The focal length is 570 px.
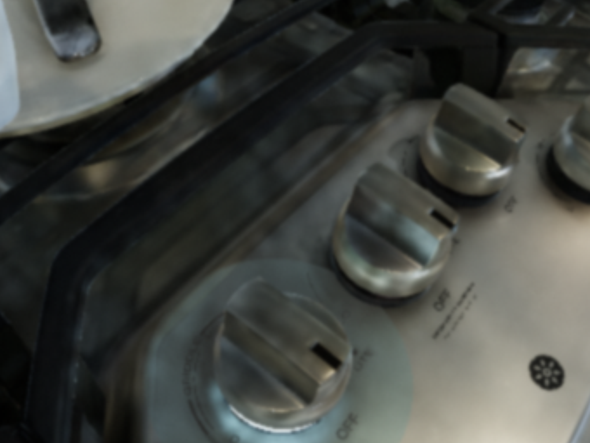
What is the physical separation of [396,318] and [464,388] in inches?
1.40

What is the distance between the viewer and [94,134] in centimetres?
21.1

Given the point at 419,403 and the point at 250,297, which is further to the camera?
the point at 419,403

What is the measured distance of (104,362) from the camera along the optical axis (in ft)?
0.730

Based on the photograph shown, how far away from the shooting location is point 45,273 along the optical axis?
248 millimetres

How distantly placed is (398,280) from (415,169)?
2.89 inches

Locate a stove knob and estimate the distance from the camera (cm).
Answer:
(478, 152), 22.1 cm

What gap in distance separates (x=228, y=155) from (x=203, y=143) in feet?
0.034

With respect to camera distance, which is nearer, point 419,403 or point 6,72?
point 6,72

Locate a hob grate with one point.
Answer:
[59, 325]

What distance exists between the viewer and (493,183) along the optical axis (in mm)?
222

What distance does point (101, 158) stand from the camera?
0.277m

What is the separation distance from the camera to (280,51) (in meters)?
0.353

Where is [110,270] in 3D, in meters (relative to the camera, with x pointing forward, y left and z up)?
(0.250, 0.085, -0.023)

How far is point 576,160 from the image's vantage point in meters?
0.230

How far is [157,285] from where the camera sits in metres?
0.246

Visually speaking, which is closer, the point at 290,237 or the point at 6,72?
the point at 6,72

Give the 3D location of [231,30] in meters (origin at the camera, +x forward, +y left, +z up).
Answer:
(0.366, 0.045, 0.127)

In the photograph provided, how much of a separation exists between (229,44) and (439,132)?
103 millimetres
